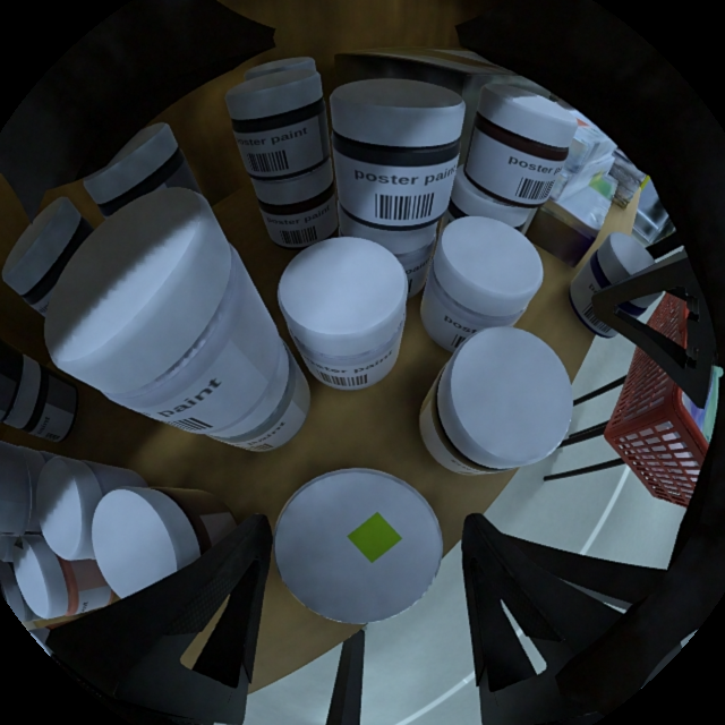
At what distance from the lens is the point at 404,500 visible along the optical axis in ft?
0.23

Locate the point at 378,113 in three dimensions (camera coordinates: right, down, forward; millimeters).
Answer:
(5, -71, 63)

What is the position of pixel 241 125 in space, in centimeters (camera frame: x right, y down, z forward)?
(-5.5, -10.8, 9.6)

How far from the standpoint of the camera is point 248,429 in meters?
0.09

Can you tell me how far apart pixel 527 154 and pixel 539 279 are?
0.178 feet

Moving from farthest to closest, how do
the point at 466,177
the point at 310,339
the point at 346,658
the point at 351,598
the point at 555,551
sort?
the point at 346,658, the point at 555,551, the point at 466,177, the point at 310,339, the point at 351,598

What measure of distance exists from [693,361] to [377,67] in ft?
0.84

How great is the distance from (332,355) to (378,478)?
46 millimetres

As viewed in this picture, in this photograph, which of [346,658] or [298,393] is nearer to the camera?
[298,393]

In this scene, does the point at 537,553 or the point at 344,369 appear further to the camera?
the point at 537,553

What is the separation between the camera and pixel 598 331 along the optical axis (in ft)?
0.46

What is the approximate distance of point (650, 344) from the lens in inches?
3.64

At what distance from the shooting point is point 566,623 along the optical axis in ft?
0.10

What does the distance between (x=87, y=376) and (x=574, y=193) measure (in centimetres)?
27.9

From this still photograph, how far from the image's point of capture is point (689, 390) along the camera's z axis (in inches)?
2.80

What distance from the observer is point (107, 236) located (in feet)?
0.14

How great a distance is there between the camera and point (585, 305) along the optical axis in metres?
0.14
